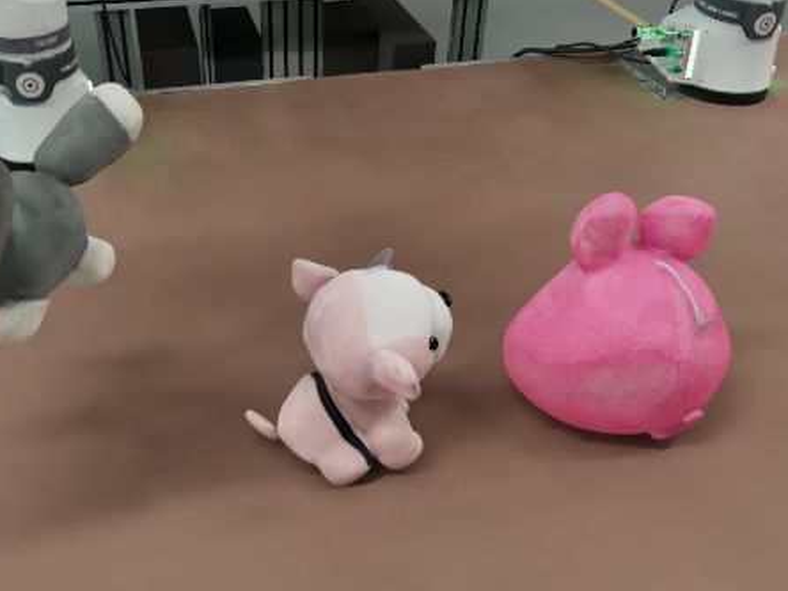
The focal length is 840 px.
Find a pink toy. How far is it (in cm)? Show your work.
Pixel: (593, 316)
Opposite edges: (606, 432), (635, 204)
Apparent size = sqrt((635 - 606)^2 + (432 - 204)^2) = 230 px
Actual size: about 19.5 cm
Depth = focal length * actual size / apparent size = 840 * 19.5 / 230 = 71.2 cm
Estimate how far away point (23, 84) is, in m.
1.064
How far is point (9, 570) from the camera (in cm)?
63.4
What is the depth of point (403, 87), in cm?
136.8
